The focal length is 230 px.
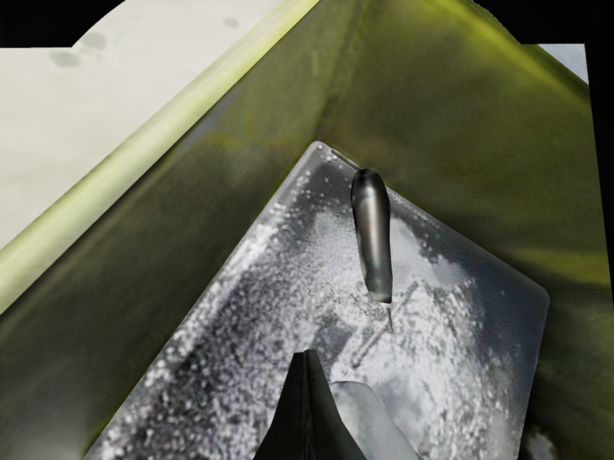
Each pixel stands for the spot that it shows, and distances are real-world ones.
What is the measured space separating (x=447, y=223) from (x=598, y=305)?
160mm

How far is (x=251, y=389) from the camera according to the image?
0.572 ft

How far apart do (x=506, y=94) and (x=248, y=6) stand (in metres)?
0.32

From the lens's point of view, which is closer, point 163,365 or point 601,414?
point 163,365

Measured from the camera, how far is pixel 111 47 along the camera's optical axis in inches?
9.25

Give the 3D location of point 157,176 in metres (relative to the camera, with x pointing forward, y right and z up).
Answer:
(0.066, -0.043, 0.015)

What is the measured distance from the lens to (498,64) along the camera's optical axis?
0.424ft

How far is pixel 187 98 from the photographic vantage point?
0.218 feet

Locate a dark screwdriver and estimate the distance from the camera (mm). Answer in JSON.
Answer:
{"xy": [364, 214], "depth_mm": 222}

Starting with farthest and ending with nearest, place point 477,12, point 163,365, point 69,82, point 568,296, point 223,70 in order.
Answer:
point 568,296, point 69,82, point 163,365, point 477,12, point 223,70

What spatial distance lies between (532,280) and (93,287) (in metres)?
0.38

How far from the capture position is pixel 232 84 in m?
0.07

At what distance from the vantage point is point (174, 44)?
0.25 meters

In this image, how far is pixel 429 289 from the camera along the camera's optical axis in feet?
0.76

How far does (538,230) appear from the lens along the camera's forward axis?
20.5 centimetres

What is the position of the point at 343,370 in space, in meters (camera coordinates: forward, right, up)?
(0.193, 0.031, -0.119)

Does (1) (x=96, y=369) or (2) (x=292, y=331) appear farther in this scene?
(2) (x=292, y=331)

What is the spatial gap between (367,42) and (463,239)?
21.9 cm
